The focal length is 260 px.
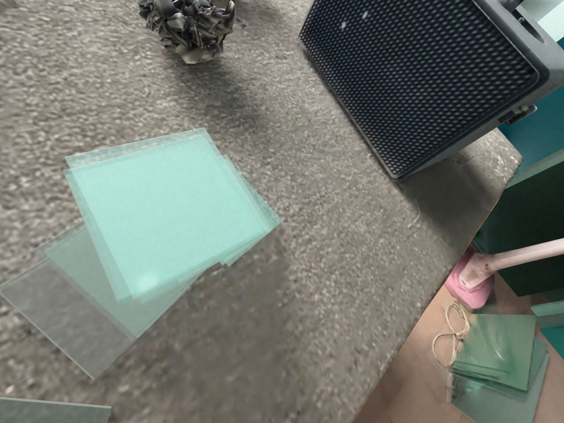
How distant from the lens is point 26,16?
0.20 meters

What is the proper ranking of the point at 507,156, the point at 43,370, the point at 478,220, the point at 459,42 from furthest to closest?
the point at 507,156, the point at 478,220, the point at 459,42, the point at 43,370

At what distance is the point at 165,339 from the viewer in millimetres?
152

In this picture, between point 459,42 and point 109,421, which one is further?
point 459,42

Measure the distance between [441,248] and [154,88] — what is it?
330mm

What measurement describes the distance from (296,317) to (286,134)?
175mm

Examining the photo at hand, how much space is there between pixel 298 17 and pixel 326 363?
0.44m

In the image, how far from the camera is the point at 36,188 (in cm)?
15.7

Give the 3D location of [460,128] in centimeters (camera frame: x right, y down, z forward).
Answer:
(15.8, -7.4, 22.8)

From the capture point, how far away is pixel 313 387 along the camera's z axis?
173 millimetres

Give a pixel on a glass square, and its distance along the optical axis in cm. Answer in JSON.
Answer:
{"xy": [197, 197], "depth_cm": 13.0}

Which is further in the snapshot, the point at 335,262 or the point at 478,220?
the point at 478,220

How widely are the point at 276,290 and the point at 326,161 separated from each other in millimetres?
146

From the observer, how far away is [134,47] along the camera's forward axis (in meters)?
0.23

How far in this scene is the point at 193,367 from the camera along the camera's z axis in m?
0.15

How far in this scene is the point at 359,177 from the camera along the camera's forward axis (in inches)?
11.11

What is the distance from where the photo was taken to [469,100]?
8.56 inches

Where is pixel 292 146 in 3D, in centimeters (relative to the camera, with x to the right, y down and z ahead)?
(1.1, -6.6, 26.1)
